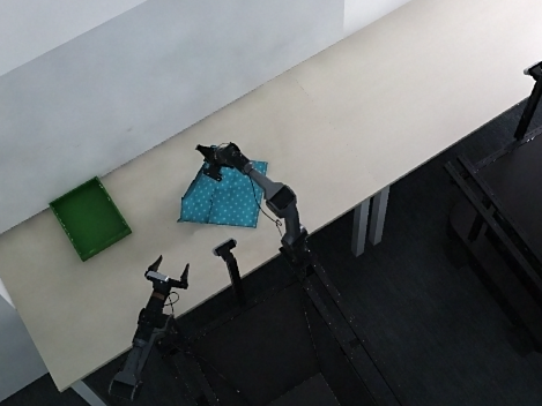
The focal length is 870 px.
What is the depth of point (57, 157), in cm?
332.7
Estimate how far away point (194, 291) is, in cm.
337.8
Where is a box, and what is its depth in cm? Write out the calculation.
Location: (89, 228)
Endpoints: (66, 232), (114, 203)
Apparent size = sqrt((114 - 66)**2 + (232 - 203)**2) = 56 px
True size ~ 22.3 cm
Distance = focal length * true size / apparent size = 870 * 22.3 / 56 = 346.4 cm
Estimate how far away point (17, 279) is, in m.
3.42
